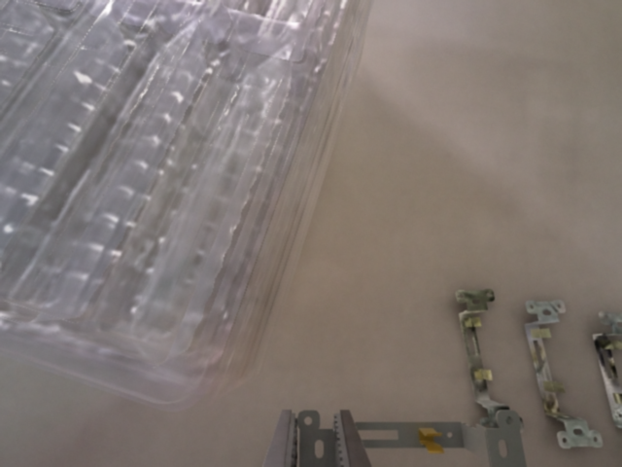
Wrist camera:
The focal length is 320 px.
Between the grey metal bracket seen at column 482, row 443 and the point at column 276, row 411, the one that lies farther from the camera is the point at column 276, row 411.
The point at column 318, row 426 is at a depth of 0.14 metres.
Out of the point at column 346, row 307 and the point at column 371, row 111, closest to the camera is the point at column 346, row 307.
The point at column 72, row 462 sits 0.24 metres from the camera.
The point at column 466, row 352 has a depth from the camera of 0.26 metres.
